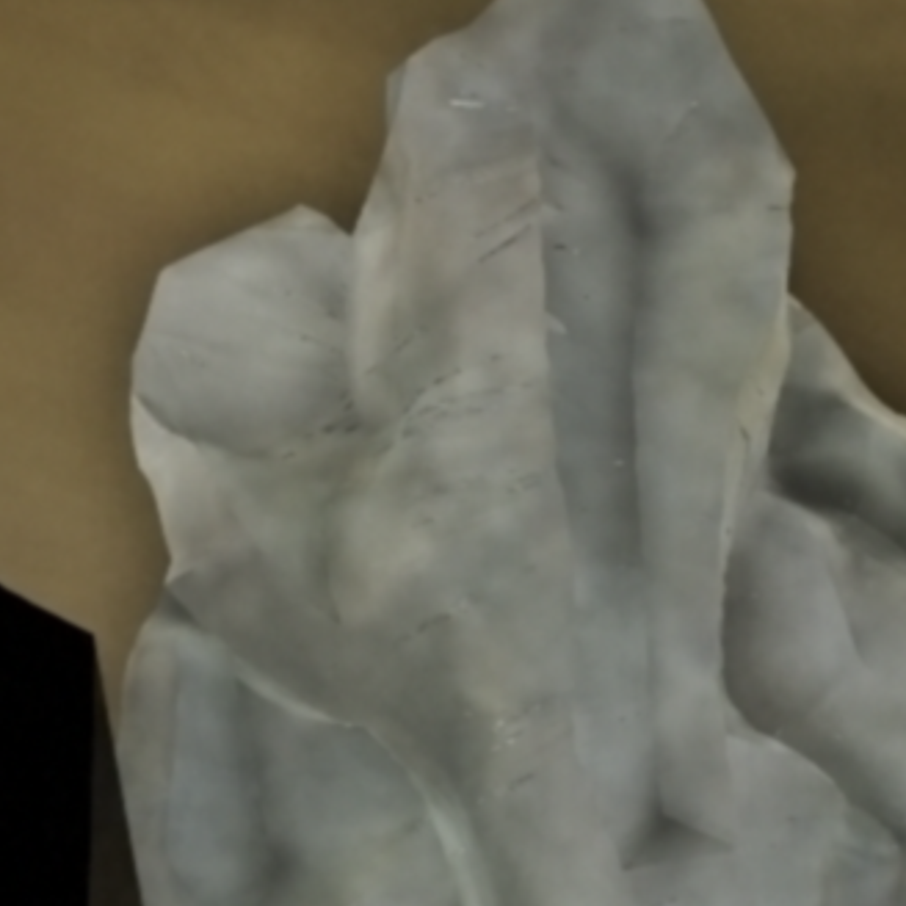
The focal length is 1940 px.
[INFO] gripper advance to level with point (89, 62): 4.8 cm
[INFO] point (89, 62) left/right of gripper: Left
